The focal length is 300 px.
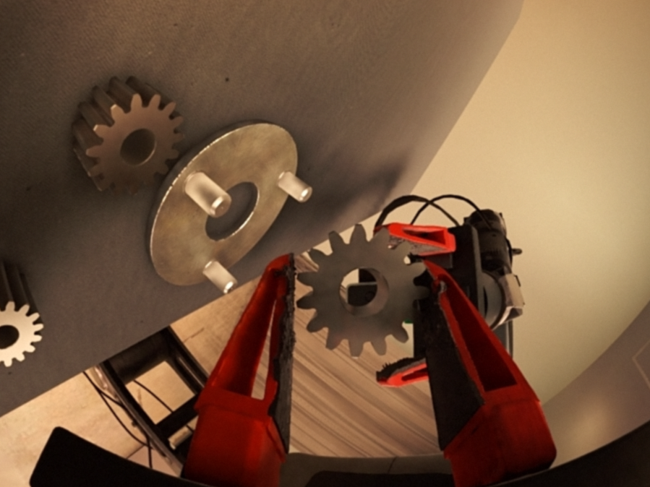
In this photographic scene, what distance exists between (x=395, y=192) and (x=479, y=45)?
1.475 feet

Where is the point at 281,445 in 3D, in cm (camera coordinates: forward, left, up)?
(5.4, 1.0, -4.4)

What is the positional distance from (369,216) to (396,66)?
44.8cm

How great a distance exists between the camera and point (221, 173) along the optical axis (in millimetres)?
169

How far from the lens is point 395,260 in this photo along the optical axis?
0.296 feet

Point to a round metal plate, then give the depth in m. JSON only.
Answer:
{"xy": [265, 152], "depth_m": 0.192}

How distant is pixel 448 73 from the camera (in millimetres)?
458

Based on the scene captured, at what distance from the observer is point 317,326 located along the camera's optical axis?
8.9cm

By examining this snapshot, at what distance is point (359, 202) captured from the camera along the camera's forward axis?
53.5cm

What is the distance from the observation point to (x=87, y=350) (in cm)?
15.4

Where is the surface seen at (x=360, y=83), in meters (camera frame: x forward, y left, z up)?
(0.245, -0.032, 0.147)

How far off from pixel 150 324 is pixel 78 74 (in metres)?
0.198

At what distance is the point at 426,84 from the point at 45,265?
1.605 ft

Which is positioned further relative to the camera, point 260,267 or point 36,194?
point 260,267

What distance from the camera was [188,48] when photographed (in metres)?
0.101

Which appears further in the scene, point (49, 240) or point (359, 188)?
point (359, 188)

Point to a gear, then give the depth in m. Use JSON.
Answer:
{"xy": [331, 315], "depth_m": 0.090}

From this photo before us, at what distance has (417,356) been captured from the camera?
17.3 cm

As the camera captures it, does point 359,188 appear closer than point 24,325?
No
